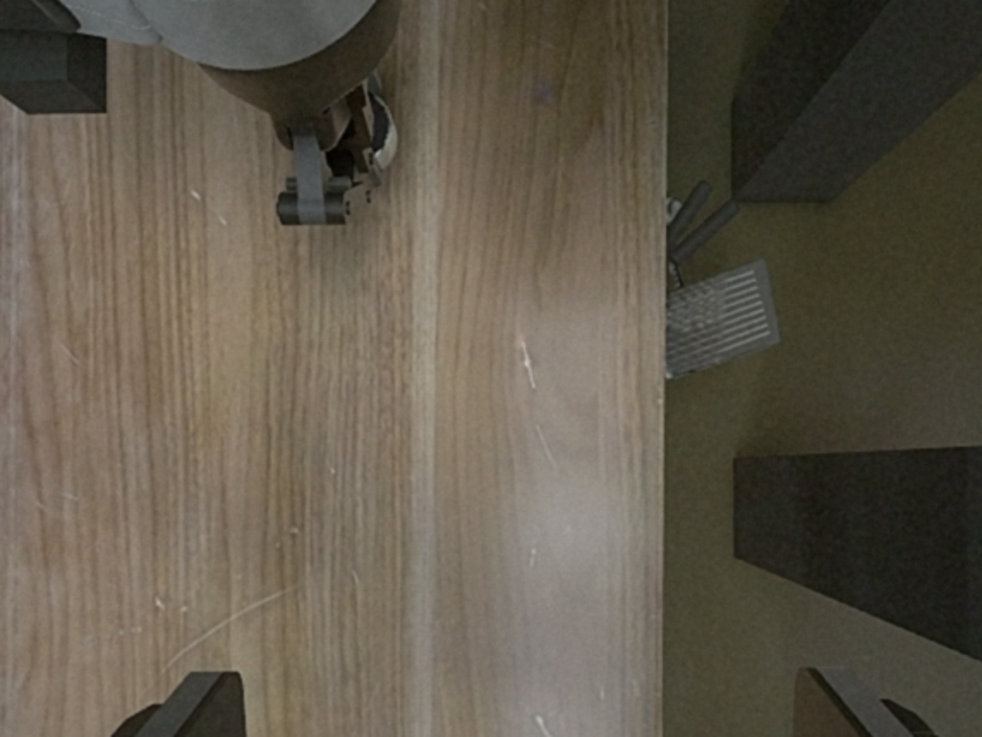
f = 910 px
Relative to the end effector, the spot at pixel (12, 475) falls on the left.
The TCP reaches the spot at pixel (248, 260) after a tool-frame translation of 12.7 centimeters left, 8.3 centimeters up and 30.7 centimeters forward.
From the hand's current position, the spot at pixel (579, 495) is to the right.
The distance between the lens and the spot at pixel (579, 495) is 43.1 centimeters.
Only counting the approach direction, the spot at pixel (12, 475) is forward of the fingertip plane by 29.0 centimeters.
